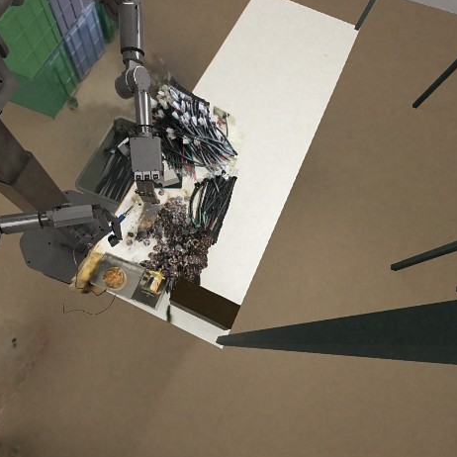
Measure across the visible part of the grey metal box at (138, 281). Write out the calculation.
True span ≈ 23.9 cm
Edge pixels: (97, 265), (165, 292)
Span in pixels = √((165 - 97)² + (292 - 265)²) = 73 px
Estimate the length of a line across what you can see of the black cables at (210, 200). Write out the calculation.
True span ≈ 15.9 cm
Edge pixels: (191, 195), (229, 206)
Span in pixels = √((229 - 191)² + (206 - 195)²) = 40 px
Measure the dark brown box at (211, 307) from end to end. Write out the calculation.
True span ≈ 21.9 cm
Edge pixels: (174, 289), (235, 319)
Span in pixels = √((235 - 174)² + (319 - 289)²) = 68 px
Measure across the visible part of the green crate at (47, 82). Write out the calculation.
True span ≈ 55.9 cm
Edge pixels: (17, 104), (75, 68)
Span in pixels = √((75 - 17)² + (104 - 68)²) = 68 px
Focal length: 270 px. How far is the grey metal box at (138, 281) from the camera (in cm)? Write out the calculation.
Distance from the camera = focal length × true span / span in pixels = 270 × 23.9 / 73 = 88.4 cm
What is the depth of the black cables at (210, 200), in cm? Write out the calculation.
Distance from the camera = focal length × true span / span in pixels = 270 × 15.9 / 40 = 107.3 cm
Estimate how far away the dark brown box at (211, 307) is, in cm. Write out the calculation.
Distance from the camera = focal length × true span / span in pixels = 270 × 21.9 / 68 = 87.0 cm
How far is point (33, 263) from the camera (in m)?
1.457
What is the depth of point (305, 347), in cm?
29.0
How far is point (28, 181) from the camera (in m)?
0.938
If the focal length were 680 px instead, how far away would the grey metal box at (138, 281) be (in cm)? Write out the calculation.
Distance from the camera = focal length × true span / span in pixels = 680 × 23.9 / 73 = 222.6 cm
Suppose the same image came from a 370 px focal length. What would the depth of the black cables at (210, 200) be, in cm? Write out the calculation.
Distance from the camera = focal length × true span / span in pixels = 370 × 15.9 / 40 = 147.1 cm
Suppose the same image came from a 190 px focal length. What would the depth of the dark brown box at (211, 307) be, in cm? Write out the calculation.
Distance from the camera = focal length × true span / span in pixels = 190 × 21.9 / 68 = 61.2 cm
